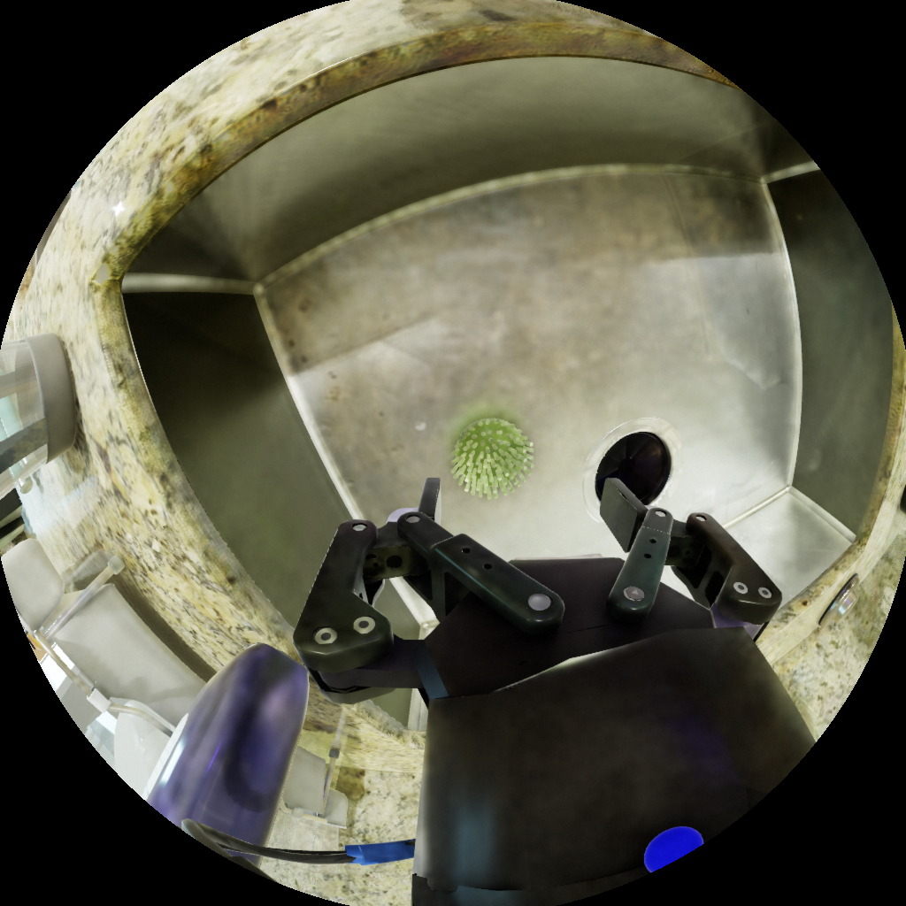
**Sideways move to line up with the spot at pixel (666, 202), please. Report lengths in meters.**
About 0.140 meters to the right.

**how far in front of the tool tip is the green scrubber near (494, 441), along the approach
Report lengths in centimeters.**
6.5 centimeters in the pointing direction.

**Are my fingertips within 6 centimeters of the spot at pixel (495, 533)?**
no

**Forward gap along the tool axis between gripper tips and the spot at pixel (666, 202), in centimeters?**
8.0 centimeters along the approach axis.

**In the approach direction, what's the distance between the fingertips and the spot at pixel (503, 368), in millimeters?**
I'd say 89 millimeters.

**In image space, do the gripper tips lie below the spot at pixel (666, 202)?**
Yes.

